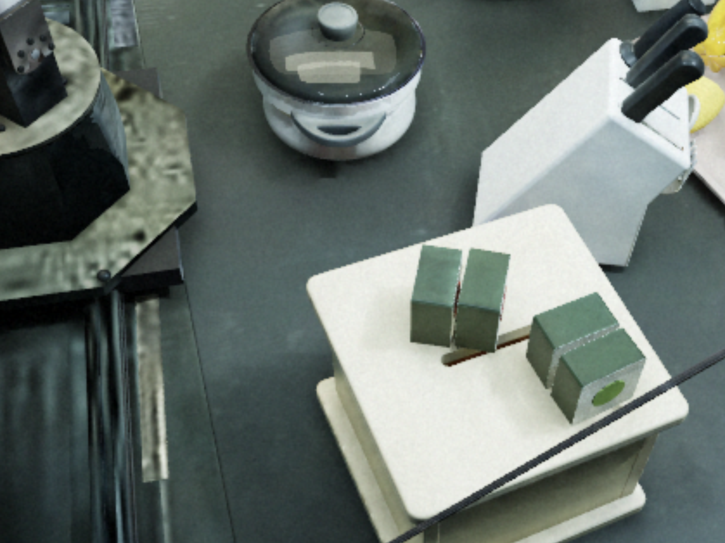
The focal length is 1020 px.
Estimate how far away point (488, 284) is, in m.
0.491
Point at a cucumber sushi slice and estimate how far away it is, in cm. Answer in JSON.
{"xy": [580, 384], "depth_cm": 46.5}
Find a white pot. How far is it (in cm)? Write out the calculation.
Location: (334, 137)
Edges: (266, 115), (413, 115)
Size in pixels = 413 − 266 = 147 px
True size ≈ 10.3 cm
Distance = focal length × true size / size in pixels = 1020 × 10.3 / 147 = 71.5 cm
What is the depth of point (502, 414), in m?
0.495
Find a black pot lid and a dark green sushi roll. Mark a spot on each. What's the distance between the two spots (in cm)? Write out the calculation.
Black pot lid: pixel (298, 51), depth ≈ 68.0 cm
Dark green sushi roll: pixel (438, 261), depth ≈ 49.7 cm
Offset in the image plane ≈ 19.0 cm
Depth offset = 68.0 − 49.7 = 18.3 cm
Distance = √(offset in the image plane² + depth offset²) = √(19.0² + 18.3²) = 26.4 cm
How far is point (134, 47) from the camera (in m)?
0.775
